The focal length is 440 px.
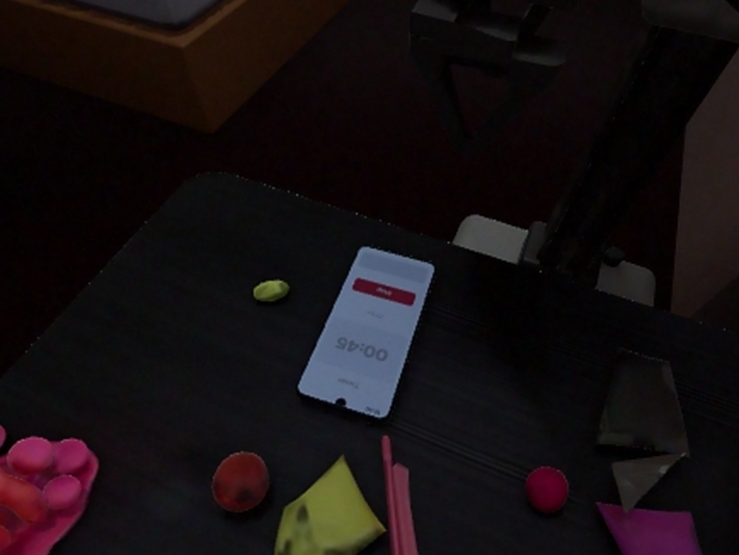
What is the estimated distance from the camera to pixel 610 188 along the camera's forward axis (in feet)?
2.325

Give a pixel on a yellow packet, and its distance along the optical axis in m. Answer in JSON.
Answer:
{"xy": [307, 535], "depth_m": 0.240}

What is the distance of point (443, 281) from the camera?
370 mm

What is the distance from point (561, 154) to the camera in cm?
155.8

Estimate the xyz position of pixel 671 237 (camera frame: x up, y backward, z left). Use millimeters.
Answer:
(117, -1328, -923)

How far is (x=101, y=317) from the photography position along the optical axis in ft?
1.144

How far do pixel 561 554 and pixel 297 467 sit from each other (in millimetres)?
170

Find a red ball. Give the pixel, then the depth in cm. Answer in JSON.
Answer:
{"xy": [247, 486], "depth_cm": 25.0}

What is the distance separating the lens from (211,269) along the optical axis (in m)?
0.377

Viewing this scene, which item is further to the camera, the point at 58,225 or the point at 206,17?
the point at 206,17

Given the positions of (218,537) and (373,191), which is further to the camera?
(373,191)

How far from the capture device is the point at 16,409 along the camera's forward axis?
0.999ft

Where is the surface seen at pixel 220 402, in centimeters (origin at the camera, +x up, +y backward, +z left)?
(-8.9, -30.7, 10.3)

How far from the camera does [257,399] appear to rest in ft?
1.012

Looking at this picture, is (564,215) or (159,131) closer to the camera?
(564,215)

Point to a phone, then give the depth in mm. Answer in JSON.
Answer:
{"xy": [360, 346], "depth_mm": 324}

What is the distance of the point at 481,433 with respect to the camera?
29.3 cm

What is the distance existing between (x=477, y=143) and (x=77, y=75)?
1.894 metres

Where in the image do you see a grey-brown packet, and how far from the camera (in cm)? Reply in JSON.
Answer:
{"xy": [641, 382], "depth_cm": 29.4}

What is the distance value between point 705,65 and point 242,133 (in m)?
1.380

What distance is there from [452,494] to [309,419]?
10.6cm
